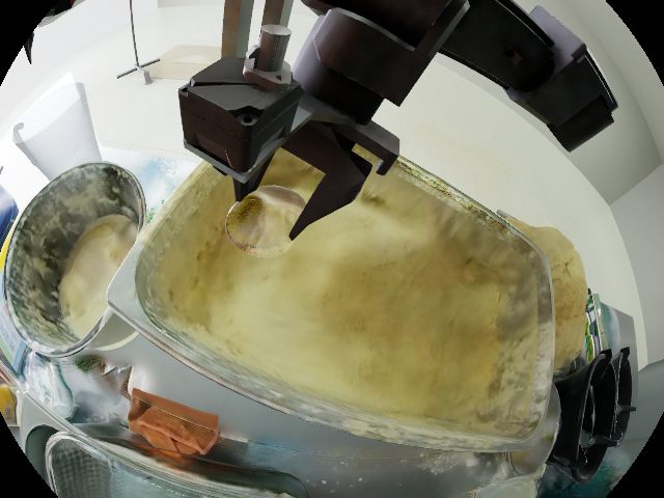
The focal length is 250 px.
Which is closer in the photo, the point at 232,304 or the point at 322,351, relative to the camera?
the point at 322,351

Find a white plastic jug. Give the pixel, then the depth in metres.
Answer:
(63,144), 0.203 metres

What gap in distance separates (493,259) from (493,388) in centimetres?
21.5

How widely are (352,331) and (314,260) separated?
0.10 metres

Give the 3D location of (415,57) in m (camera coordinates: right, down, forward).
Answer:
(0.037, -0.085, 0.087)

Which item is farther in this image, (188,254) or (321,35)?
(188,254)

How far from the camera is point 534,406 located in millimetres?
224

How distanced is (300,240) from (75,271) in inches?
14.28

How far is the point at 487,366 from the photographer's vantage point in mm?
318

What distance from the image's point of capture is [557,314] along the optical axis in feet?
1.06

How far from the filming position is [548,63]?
0.12 meters

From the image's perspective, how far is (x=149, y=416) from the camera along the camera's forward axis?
0.598 feet

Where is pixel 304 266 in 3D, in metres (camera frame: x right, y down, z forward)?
(-0.035, 0.022, 0.325)

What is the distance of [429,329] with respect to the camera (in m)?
0.34

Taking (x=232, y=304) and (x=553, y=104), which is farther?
(x=232, y=304)

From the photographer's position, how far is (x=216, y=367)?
0.515 ft

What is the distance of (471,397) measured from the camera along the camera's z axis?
0.28 m

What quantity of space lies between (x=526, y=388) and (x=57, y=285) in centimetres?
71.4
